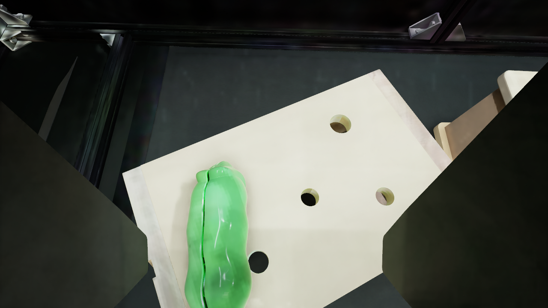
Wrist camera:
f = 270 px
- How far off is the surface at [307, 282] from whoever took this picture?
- The depth is 15.4 cm.
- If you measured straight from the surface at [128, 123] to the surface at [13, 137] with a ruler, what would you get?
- ~32.4 cm
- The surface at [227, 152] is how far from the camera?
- About 18.3 cm.
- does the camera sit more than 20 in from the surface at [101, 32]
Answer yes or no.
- No
